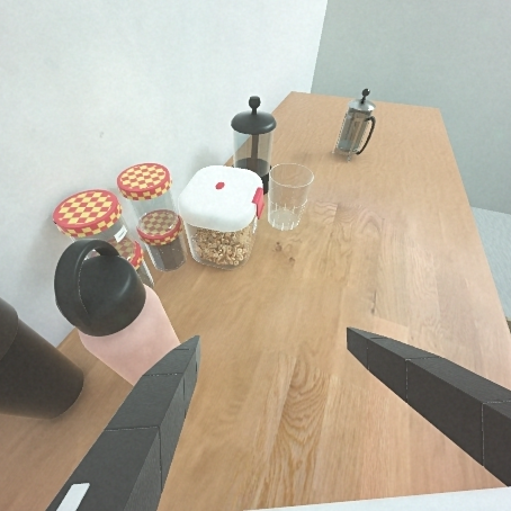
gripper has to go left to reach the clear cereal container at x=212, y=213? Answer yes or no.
Yes.
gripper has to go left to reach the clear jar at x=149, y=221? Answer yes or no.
Yes.
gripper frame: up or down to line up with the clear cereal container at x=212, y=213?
Up.
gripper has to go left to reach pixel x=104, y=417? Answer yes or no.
Yes.
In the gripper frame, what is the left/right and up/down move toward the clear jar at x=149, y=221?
Left: 14.5 cm, then up: 8.7 cm.
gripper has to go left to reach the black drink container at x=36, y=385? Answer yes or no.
Yes.
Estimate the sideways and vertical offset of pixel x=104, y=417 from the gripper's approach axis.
Left: 18.8 cm, then down: 17.7 cm.
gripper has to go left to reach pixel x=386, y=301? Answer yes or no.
No.
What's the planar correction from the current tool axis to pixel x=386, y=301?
Right: 26.1 cm, then down: 5.1 cm.
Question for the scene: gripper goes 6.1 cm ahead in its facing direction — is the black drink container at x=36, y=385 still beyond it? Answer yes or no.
Yes.
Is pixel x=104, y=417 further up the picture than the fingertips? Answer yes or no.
No.
